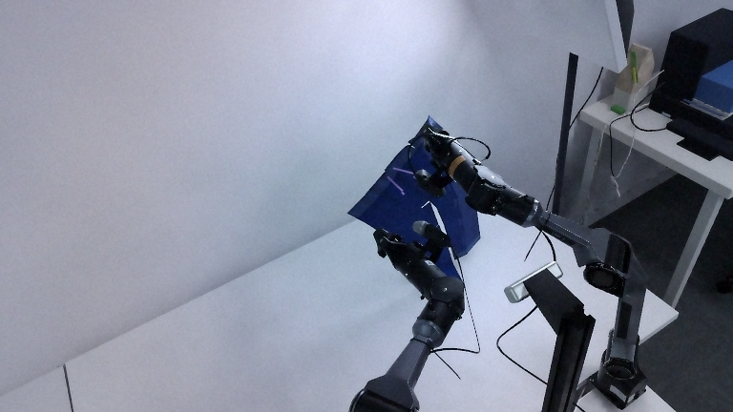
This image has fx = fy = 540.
The estimated depth of point 727,322 from the camera is 2.15 m.
Point 470,90 lies at roughly 1.69 m from the camera.
The scene depth at point 506,31 is 1.64 m.
Point 235,229 appears at a camera distance of 1.51 m.
Between point 587,48 and point 238,354, the one that lies farther from the camera is point 238,354.
The depth of point 364,307 is 1.47 m.
